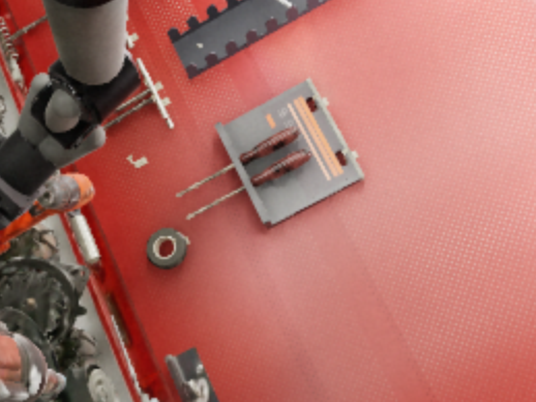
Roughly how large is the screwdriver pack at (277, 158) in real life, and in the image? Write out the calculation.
Physical span ~ 16.8 cm
Endpoints: (240, 178), (338, 128)
Span in pixels = sqrt((338 - 240)**2 + (178 - 128)**2) = 110 px
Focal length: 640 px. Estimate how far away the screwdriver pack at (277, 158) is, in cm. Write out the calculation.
Depth = focal length * physical span / span in pixels = 640 * 16.8 / 110 = 97.7 cm
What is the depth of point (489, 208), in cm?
90.9
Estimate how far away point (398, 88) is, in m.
0.971
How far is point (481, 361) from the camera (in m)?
0.875
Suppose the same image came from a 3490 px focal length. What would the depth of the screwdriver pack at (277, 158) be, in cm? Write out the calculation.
Depth = focal length * physical span / span in pixels = 3490 * 16.8 / 110 = 533.0 cm
